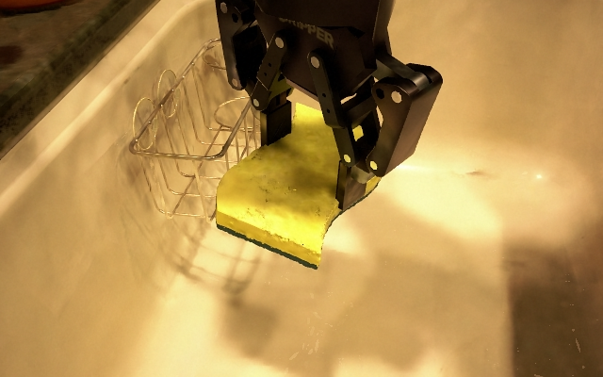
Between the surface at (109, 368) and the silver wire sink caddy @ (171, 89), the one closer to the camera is the surface at (109, 368).
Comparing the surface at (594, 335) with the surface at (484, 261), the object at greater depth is the surface at (484, 261).
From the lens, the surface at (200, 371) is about 43 centimeters away.
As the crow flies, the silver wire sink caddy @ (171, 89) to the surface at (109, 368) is 21 centimeters.
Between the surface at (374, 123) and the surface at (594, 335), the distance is 24 centimeters.
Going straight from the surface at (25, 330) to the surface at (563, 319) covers 37 centimeters.
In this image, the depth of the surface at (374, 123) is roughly 33 centimeters.
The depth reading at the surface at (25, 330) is 32 centimeters.
